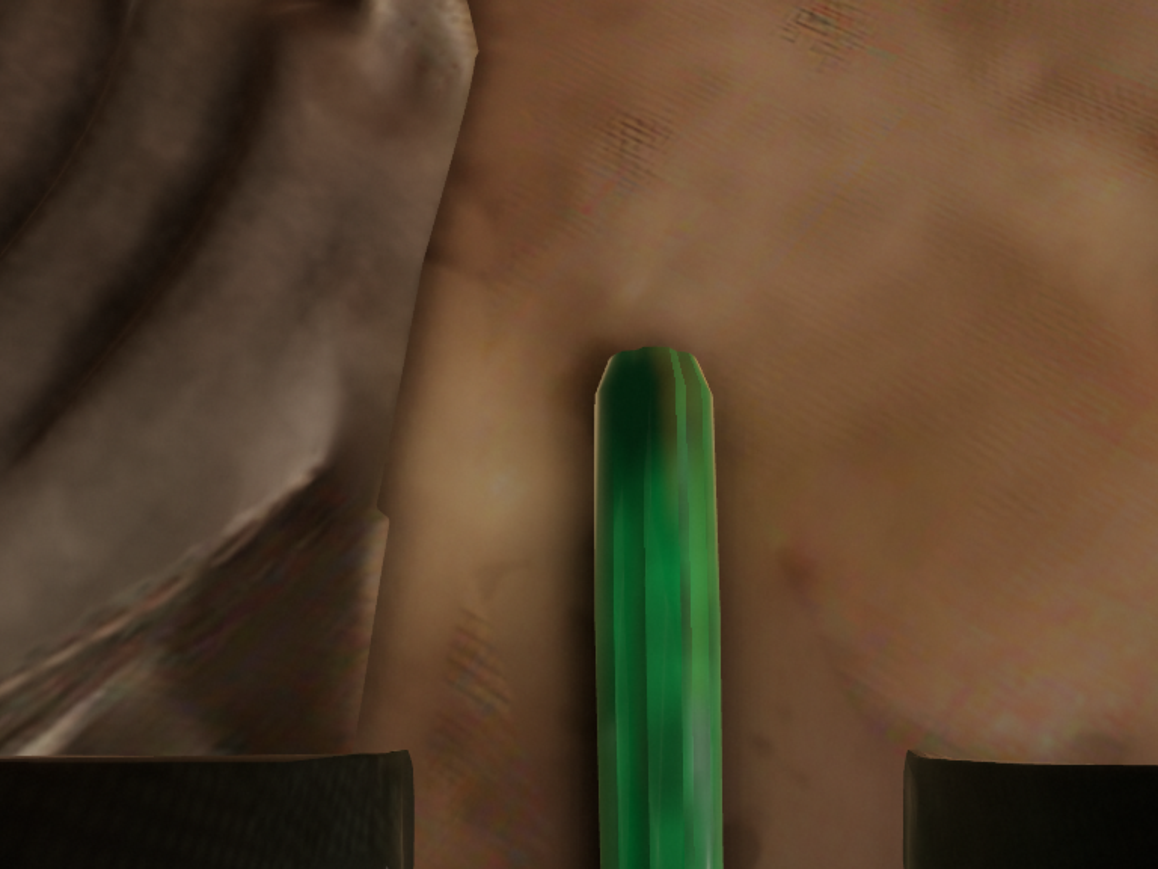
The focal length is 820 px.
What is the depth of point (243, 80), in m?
0.14
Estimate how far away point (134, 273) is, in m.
0.12
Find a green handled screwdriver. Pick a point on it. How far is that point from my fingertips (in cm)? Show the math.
Where the fingertips would meet: pixel (650, 825), depth ≈ 7.5 cm
Green handled screwdriver: pixel (649, 681), depth ≈ 10.5 cm
Ahead = object depth - fingertip depth = 10.5 - 7.5 = 3.0 cm
Right of the fingertips ≈ -0.1 cm
Down from the fingertips ≈ -0.5 cm
Distance = √(ahead² + right² + down²) = √(3.0² + (-0.1)² + (-0.5)²) = 3.0 cm
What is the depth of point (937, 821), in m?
0.06
